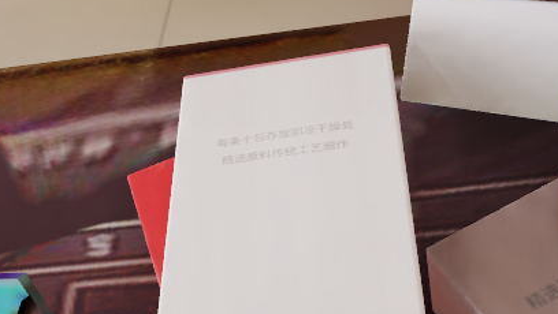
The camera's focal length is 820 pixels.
Need depth of the point at 384,126 from the camera. Answer in meters.

0.318m

Need depth of the point at 281,97 from the camera. Answer in meters.

0.341m

Need depth of the point at 447,92 from the camera. Answer in meters.

0.365m

